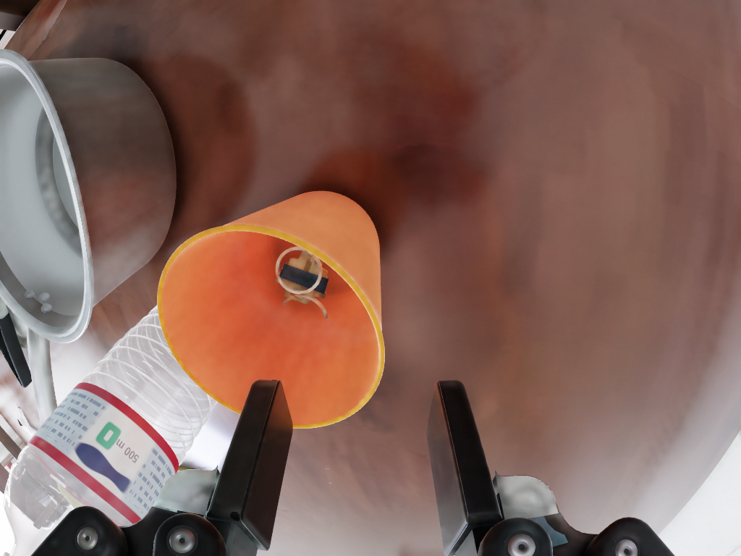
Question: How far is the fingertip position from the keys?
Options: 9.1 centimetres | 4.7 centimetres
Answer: 9.1 centimetres

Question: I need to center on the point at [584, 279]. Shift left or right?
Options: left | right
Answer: right

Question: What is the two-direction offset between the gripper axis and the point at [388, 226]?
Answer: 1.2 centimetres to the right / 1.1 centimetres up

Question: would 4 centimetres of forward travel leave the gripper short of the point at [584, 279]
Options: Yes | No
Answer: Yes

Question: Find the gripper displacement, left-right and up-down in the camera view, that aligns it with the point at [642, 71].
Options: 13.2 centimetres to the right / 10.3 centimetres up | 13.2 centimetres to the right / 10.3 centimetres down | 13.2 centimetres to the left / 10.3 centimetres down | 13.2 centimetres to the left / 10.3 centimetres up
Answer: 13.2 centimetres to the right / 10.3 centimetres up

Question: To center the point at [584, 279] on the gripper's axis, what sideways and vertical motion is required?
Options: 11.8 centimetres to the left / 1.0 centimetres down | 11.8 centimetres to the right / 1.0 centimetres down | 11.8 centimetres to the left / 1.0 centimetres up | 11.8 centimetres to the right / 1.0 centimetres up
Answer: 11.8 centimetres to the right / 1.0 centimetres down

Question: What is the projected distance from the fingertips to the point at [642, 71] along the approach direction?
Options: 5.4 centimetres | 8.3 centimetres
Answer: 8.3 centimetres

